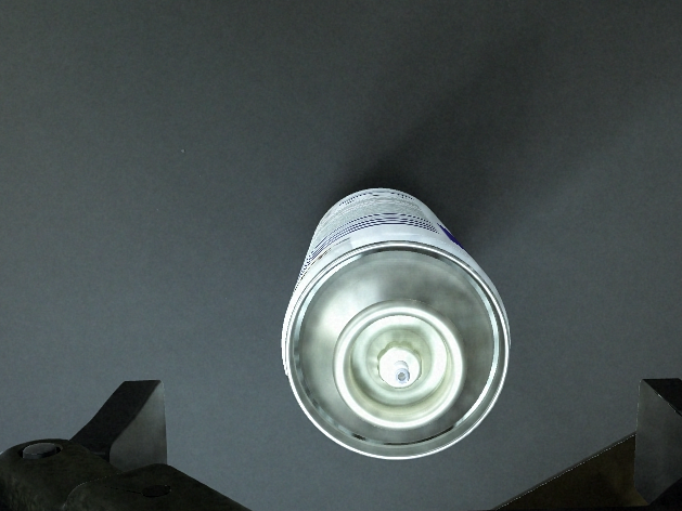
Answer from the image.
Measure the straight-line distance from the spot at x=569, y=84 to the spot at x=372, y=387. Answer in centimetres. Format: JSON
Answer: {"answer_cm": 21.1}
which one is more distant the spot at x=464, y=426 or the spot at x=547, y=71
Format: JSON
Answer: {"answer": "spot at x=547, y=71"}
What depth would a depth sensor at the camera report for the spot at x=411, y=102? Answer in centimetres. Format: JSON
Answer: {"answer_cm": 38.4}
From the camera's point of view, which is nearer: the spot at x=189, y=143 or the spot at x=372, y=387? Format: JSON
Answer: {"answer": "spot at x=372, y=387"}
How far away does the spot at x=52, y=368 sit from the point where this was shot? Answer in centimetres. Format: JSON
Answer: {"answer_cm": 40.4}
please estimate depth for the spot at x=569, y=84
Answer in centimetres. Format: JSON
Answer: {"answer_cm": 38.2}
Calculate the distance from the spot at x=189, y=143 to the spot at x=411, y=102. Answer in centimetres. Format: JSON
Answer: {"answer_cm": 9.7}
